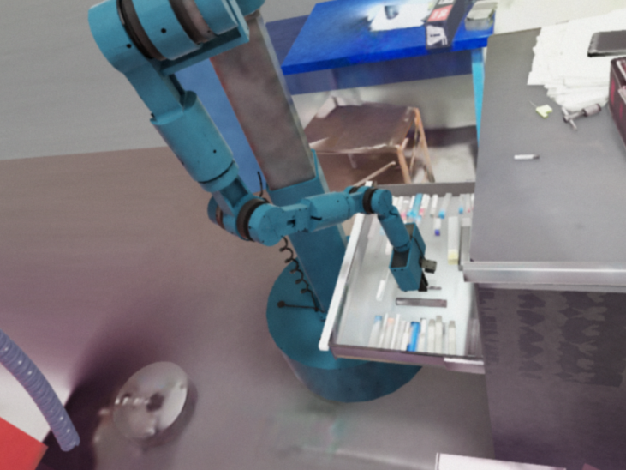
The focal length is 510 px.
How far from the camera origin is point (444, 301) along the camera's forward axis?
124.2cm

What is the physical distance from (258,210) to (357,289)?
55.2 centimetres

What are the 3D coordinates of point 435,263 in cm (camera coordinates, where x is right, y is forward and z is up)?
(29.3, 121.7, -6.9)

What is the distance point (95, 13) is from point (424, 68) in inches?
66.25

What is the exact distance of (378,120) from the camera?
210.3 centimetres

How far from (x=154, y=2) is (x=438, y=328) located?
2.974ft

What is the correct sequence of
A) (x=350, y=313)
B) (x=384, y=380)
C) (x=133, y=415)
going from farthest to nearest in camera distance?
1. (x=133, y=415)
2. (x=384, y=380)
3. (x=350, y=313)

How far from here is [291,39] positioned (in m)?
2.27

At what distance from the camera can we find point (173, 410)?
6.041ft

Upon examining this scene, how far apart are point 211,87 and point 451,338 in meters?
1.65

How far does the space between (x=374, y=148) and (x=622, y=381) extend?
49.15 inches

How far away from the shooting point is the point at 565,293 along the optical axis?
797 mm

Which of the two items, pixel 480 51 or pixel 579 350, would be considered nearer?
pixel 579 350

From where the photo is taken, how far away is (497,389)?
1.08 meters

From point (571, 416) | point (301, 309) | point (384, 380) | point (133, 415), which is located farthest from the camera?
point (133, 415)

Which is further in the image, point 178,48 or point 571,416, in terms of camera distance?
point 571,416

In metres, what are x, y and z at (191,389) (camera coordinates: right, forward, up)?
(-0.458, 1.921, -0.583)

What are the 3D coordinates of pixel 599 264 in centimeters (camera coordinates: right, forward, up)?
(37.3, 66.3, -3.8)

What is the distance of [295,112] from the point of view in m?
1.26

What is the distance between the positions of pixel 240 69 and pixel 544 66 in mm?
624

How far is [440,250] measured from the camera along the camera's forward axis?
4.528 feet

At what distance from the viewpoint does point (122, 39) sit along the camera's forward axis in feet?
2.15

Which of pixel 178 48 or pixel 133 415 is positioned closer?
pixel 178 48
